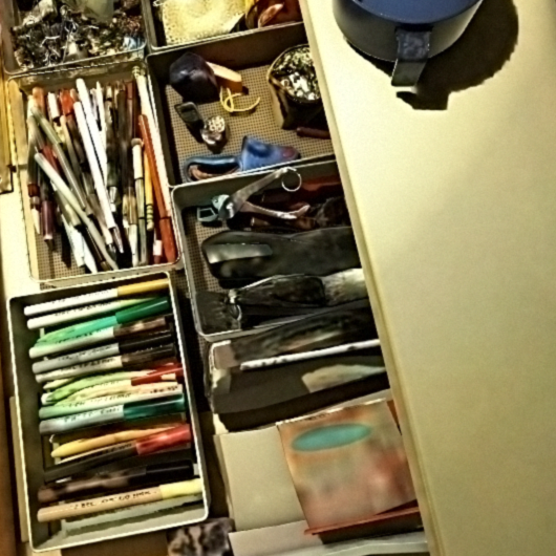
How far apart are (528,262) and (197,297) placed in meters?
0.30

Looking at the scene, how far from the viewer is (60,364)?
1.742 feet

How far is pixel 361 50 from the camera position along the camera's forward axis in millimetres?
424

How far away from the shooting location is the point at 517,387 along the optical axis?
36.1 centimetres

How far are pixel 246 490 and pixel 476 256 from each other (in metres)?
0.29

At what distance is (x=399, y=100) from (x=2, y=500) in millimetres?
479

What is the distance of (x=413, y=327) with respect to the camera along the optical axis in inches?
14.62

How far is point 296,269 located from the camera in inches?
21.70

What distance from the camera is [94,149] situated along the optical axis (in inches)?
24.30

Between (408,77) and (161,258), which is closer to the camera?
(408,77)

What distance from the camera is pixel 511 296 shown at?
0.38 m

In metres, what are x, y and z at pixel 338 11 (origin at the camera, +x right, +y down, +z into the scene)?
(0.041, -0.181, 0.405)

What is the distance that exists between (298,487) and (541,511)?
0.602 feet

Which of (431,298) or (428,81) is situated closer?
(431,298)

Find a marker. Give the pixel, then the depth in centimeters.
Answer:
(122,451), 50.5 centimeters

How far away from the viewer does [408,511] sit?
0.43 meters

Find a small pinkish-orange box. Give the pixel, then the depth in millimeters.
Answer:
(353, 456), 460 millimeters

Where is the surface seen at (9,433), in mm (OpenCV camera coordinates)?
(-258, 150, 552)

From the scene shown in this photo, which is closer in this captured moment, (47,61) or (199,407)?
(199,407)
